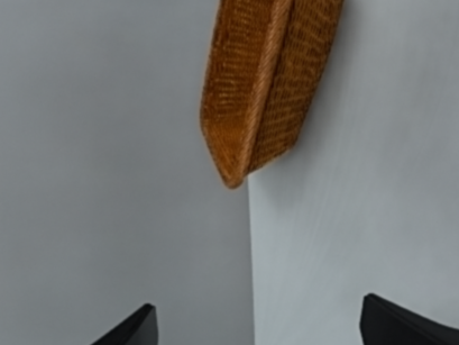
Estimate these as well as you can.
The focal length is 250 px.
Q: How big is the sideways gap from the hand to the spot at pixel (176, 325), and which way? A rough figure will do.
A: Left by 0.11 m
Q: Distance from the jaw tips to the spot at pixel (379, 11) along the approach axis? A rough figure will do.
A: 0.10 m
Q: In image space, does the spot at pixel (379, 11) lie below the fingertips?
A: No
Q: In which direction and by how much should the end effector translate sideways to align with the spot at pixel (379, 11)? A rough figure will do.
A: Right by 0.13 m
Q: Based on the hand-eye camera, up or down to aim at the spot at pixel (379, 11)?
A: Up
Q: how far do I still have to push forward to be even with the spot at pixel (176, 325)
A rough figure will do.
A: 0.36 m
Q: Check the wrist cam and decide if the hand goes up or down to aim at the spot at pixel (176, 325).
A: Down
